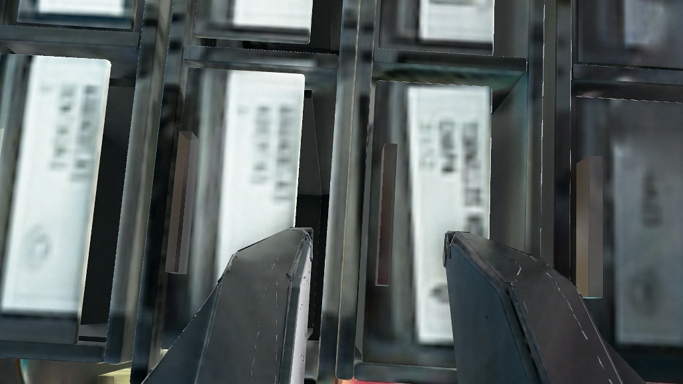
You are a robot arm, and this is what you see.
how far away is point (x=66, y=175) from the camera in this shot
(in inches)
approx. 4.5 inches
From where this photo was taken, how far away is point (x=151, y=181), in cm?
approx. 12.0 centimeters
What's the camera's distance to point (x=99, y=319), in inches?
approx. 6.6 inches
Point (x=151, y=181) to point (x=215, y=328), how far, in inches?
approx. 2.4 inches
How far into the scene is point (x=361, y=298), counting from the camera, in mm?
approx. 147 millimeters
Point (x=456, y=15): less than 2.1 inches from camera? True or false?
false
